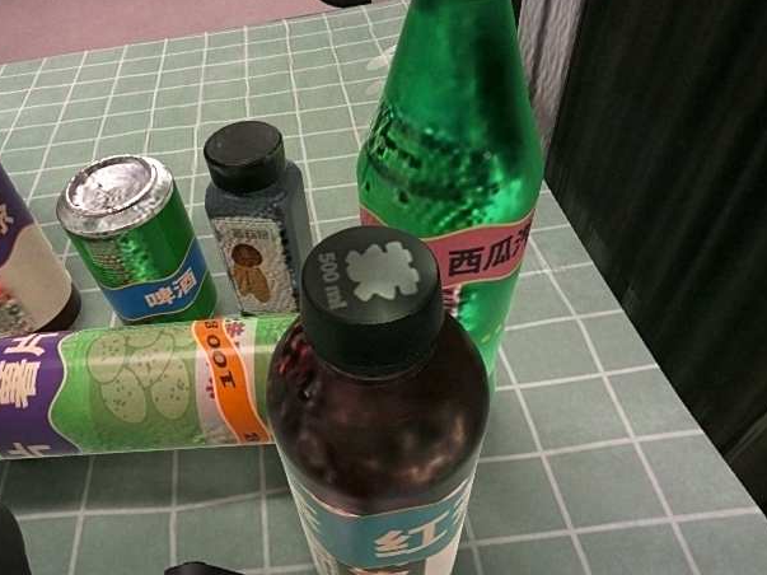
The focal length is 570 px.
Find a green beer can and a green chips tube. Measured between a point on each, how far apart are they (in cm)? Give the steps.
Green beer can: pixel (154, 243), depth ≈ 28.6 cm
Green chips tube: pixel (59, 402), depth ≈ 26.3 cm
Offset in the image plane ≈ 8.4 cm
Depth offset = 28.6 − 26.3 = 2.3 cm
Straight-line distance = √(offset in the image plane² + depth offset²) = √(8.4² + 2.3²) = 8.7 cm
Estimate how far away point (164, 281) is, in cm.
30.4
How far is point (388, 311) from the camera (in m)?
0.118
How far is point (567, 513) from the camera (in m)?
0.259
